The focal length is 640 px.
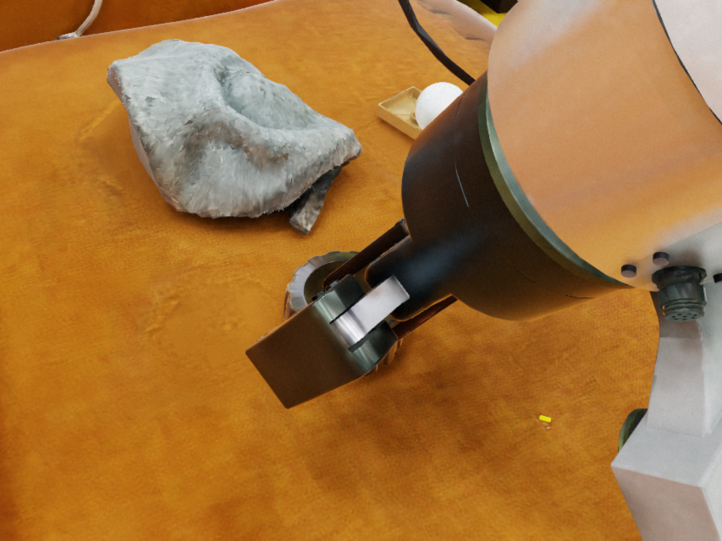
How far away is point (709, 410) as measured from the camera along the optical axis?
14.8 centimetres

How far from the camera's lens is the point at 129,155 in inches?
16.52

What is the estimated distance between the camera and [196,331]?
13.03 inches

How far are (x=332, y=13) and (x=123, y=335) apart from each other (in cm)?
37.6

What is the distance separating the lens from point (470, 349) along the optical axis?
0.33 metres

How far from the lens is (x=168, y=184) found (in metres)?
0.36

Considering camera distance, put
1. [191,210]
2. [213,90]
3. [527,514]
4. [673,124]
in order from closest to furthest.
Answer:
[673,124], [527,514], [213,90], [191,210]

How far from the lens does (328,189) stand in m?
0.41

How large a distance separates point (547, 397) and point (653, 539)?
0.16 metres

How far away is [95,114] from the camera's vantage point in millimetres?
447

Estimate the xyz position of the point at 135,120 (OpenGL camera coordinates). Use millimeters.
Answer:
(-118, 79, -341)

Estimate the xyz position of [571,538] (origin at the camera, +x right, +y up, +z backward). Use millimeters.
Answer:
(89, -113, -268)

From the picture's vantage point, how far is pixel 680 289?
13.7cm

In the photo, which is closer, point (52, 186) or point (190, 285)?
point (190, 285)

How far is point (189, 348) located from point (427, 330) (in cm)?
12.2

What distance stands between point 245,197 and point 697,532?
0.28 m

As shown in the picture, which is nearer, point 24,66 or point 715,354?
point 715,354

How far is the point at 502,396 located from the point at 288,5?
43.0 cm

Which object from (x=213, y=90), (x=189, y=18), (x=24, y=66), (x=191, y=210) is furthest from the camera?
(x=189, y=18)

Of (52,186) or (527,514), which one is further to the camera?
(52,186)

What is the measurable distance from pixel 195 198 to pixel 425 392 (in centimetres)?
17.1

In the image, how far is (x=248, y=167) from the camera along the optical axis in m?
0.36

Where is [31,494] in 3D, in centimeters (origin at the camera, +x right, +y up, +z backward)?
(-13.9, -9.5, -27.6)
